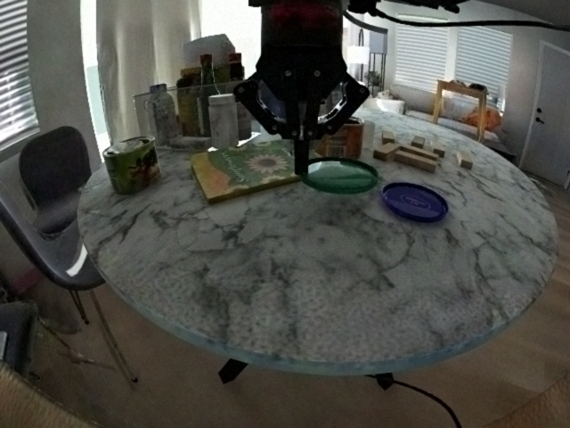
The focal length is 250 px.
Input: the depth at pixel [537, 250] in cm?
Output: 18.9
Input: Is the blue lid located at [401, 196] nearer to the camera than the chair located at [76, 265], or the other way round?
Output: blue lid
Input: I want to know how far pixel [28, 200] is from the camera. Use cm.
Output: 88.2
Input: Quick sanity check: the green magazine located at [262, 160] more than 19 centimeters out from the camera?
Output: Yes.
Input: What's the z-distance of the wooden block located at [427, 166] from the camera in cm?
Output: 36.2
Input: Work out how far pixel [110, 210] is from the camera's viewpoint. Use cm.
Output: 27.4
Input: camera to pixel [53, 52] longer than camera to pixel [330, 324]?
Output: Yes.
